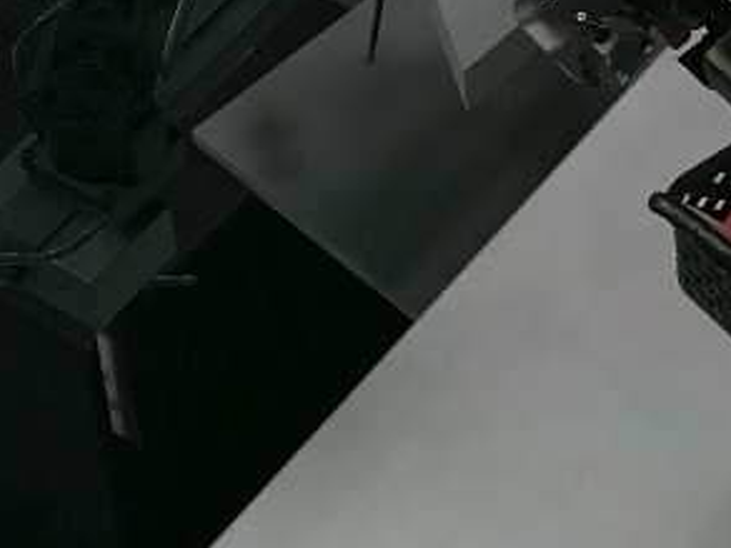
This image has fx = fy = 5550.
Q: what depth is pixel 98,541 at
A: 3.55 m
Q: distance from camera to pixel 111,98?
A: 2.86 m
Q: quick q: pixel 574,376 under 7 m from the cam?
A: Yes
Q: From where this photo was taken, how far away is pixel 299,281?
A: 3.55 m
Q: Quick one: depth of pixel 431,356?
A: 3.15 m
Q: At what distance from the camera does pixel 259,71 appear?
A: 3.53 m
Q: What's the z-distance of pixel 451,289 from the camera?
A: 3.18 m
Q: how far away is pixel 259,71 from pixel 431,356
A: 0.43 m
